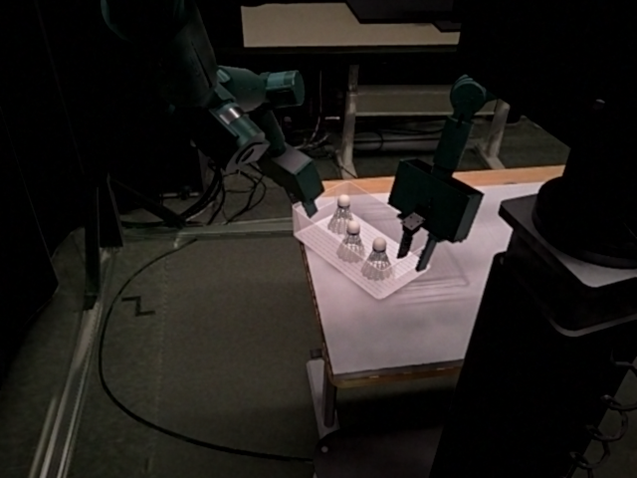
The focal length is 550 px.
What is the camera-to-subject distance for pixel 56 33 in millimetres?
1866

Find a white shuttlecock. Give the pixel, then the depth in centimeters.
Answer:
(376,248), 101.7 centimeters

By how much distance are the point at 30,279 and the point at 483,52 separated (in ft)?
5.802

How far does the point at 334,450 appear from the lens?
3.630 feet

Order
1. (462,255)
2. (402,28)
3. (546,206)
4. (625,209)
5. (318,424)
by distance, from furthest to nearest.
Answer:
(402,28), (318,424), (462,255), (546,206), (625,209)

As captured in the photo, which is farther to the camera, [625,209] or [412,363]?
[412,363]

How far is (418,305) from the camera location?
3.289 feet

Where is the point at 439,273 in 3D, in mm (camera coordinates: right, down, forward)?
(235, 67, 1073)

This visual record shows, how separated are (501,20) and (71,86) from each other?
74.98 inches

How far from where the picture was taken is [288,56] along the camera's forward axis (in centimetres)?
180.5

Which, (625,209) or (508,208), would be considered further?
(508,208)

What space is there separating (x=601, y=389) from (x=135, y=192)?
5.802ft

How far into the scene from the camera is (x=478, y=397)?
0.746 metres

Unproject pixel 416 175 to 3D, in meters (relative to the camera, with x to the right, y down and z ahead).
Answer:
(0.167, -0.107, 0.937)

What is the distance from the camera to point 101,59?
172.1 cm

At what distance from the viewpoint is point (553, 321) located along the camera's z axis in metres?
0.578

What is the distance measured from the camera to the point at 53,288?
193.1cm

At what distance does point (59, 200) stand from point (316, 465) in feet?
5.048
